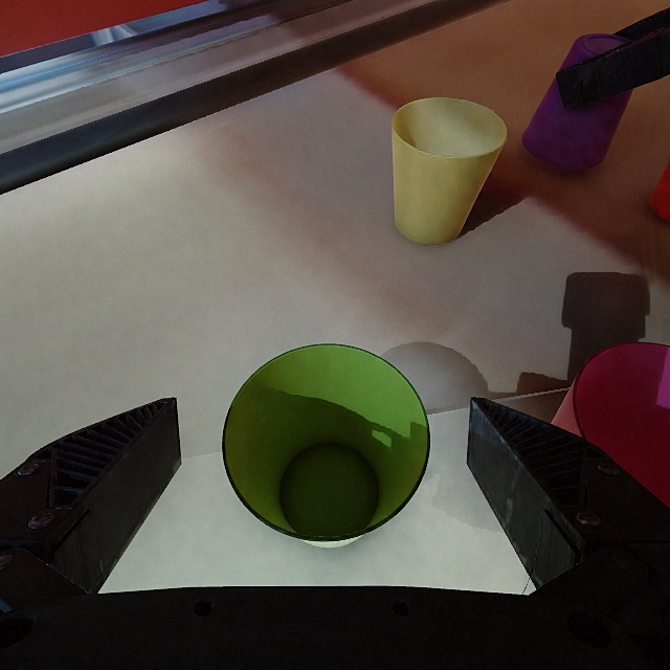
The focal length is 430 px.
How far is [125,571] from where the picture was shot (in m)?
0.201

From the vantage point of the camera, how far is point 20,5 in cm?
34.2

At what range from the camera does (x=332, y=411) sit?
212mm

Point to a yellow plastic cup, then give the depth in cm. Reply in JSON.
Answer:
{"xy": [464, 142], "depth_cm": 31.5}

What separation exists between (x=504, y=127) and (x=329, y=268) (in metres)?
0.149

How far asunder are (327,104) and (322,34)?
0.110 meters

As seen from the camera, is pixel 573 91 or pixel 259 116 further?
pixel 259 116

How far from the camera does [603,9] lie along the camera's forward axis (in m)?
0.617

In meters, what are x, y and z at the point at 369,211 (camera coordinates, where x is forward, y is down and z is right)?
(0.353, -0.102, 0.028)

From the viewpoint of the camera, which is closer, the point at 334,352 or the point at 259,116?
the point at 334,352

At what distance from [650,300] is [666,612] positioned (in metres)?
0.283

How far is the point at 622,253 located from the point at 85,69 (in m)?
0.493

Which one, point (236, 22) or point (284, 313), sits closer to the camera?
point (284, 313)

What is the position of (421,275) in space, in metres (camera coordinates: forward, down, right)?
(0.311, -0.043, 0.063)

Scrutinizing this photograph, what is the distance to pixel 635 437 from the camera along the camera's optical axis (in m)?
0.211

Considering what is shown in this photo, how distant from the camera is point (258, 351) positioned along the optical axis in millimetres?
273

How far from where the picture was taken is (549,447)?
0.393ft

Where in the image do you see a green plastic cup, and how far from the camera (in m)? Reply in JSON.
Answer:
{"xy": [291, 458], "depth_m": 0.227}

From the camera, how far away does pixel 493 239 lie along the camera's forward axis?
0.334 metres
